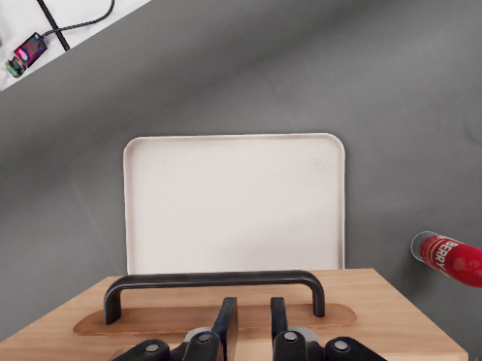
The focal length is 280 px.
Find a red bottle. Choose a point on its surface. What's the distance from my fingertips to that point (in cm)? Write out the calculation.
Where the fingertips would meet: pixel (254, 315), depth ~ 15.1 cm
Red bottle: pixel (446, 251), depth ~ 38.4 cm
Ahead = object depth - fingertip depth = 38.4 - 15.1 = 23.3 cm
Right of the fingertips ~ 26.7 cm
Down from the fingertips ~ 1.9 cm
Straight-line distance = sqrt(ahead**2 + right**2 + down**2) = sqrt(23.3**2 + 26.7**2 + 1.9**2) = 35.5 cm
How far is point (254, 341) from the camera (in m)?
0.18
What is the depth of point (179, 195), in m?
0.49
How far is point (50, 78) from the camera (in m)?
0.49
